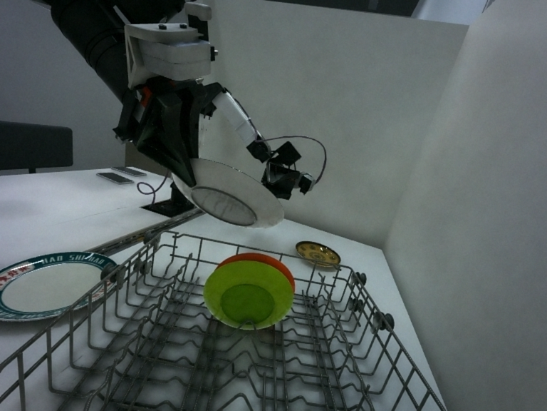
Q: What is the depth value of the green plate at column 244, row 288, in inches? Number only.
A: 14.1
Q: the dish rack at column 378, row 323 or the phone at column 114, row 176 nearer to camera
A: dish rack
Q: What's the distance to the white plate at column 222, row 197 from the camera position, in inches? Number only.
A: 12.5
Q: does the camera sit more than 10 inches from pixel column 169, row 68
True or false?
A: False.
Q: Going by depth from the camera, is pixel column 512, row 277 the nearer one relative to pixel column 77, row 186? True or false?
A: True.
